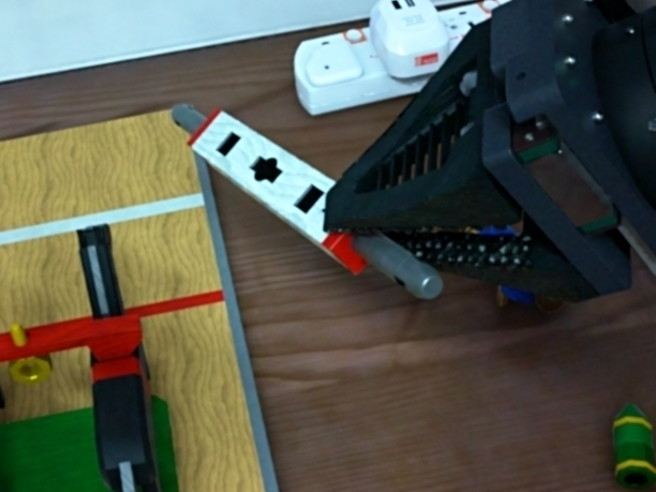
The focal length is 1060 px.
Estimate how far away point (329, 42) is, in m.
0.793
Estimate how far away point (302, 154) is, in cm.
74.3
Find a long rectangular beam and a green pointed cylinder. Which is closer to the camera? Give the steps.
Long rectangular beam: at (222, 136), depth ≈ 43.2 cm
Green pointed cylinder: at (638, 450), depth ≈ 52.6 cm
Compare the depths: 43.2 < 52.6
Closer to the camera: long rectangular beam
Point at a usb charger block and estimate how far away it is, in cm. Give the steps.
Pixel: (411, 33)
Edge pixels: (375, 52), (441, 19)
Apparent span = sqrt((441 - 375)^2 + (52 - 19)^2) = 74 px
Physical span ≈ 5.4 cm
Distance from the camera = focal length * physical span / apparent span = 1060 * 5.4 / 74 = 77.4 cm
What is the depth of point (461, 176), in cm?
28.6
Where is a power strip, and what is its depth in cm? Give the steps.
Pixel: (319, 71)
Edge pixels: (304, 70), (357, 58)
Apparent span = sqrt((357 - 304)^2 + (70 - 58)^2) = 54 px
Physical span ≈ 4.0 cm
Distance from the camera = focal length * physical span / apparent span = 1060 * 4.0 / 54 = 78.5 cm
